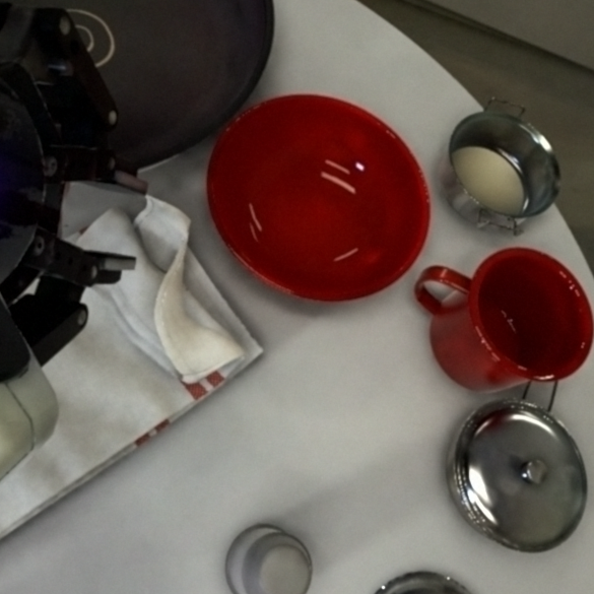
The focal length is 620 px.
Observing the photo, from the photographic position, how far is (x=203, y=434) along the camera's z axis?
417 mm

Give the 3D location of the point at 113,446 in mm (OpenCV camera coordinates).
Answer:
(-111, 89, 389)

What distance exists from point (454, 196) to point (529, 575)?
0.918ft

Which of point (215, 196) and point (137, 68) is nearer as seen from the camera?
point (215, 196)

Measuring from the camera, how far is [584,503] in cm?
42.7

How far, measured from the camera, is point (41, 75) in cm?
20.3

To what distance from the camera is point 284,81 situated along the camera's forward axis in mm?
522

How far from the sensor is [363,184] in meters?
0.49

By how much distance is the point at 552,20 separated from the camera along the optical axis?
5.000 ft

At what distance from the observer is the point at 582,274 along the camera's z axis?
20.61 inches

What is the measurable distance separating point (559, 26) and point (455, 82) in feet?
3.98

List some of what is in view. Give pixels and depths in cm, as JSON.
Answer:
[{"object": "round steel lid", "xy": [533, 451], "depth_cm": 42.4}, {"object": "small shaker", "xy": [262, 553], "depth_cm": 33.9}, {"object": "red bowl", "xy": [279, 160], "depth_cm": 47.9}, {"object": "red mug", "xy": [528, 290], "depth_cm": 45.5}, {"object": "small steel pan", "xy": [455, 441], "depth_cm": 43.7}]

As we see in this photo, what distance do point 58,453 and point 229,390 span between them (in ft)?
0.37

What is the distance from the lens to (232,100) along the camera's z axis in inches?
18.73

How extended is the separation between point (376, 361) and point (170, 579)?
194mm

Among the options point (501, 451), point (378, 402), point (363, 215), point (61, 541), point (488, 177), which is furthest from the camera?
point (488, 177)

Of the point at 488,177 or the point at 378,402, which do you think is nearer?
the point at 378,402

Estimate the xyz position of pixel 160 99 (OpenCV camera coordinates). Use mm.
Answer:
(-107, -157, 485)
